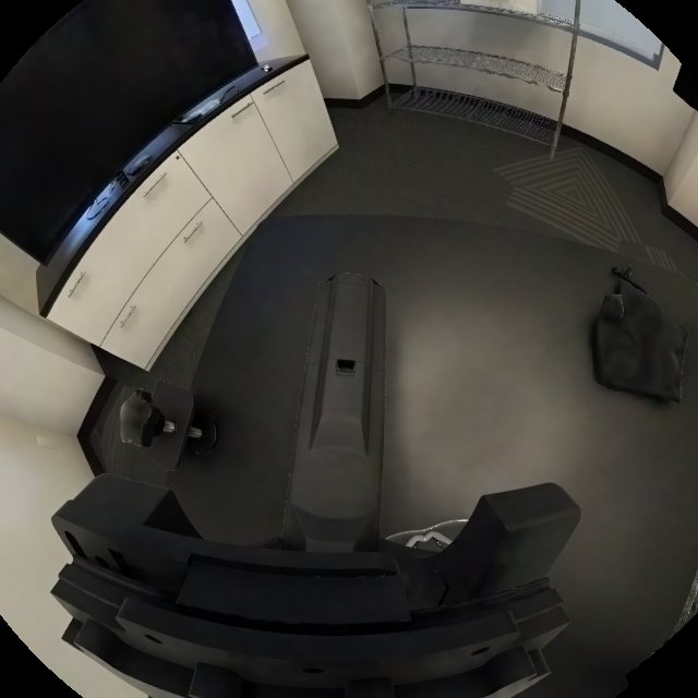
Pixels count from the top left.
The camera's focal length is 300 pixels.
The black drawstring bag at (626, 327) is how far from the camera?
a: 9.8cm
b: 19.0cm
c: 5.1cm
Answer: b: 19.0cm
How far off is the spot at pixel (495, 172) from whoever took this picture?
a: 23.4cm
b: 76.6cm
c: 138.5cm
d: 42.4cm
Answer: c: 138.5cm
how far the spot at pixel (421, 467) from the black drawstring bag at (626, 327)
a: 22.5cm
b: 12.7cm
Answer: a: 22.5cm
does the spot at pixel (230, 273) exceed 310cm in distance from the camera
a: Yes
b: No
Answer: b: No
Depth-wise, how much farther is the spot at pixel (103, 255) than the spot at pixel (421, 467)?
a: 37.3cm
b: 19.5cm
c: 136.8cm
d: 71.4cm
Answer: d: 71.4cm
